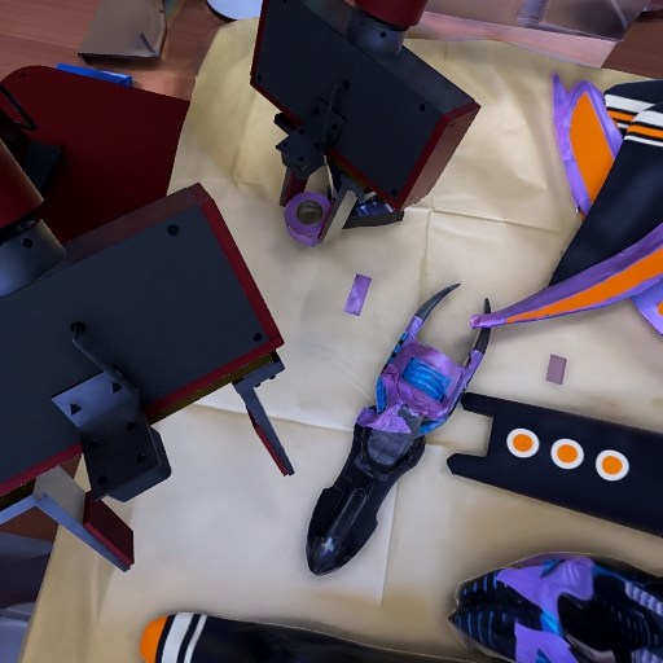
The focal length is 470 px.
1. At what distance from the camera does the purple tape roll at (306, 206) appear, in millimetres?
430 mm
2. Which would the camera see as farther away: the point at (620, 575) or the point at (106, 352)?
the point at (620, 575)
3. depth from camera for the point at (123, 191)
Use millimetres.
896 mm
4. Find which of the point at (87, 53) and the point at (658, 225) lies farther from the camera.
the point at (87, 53)
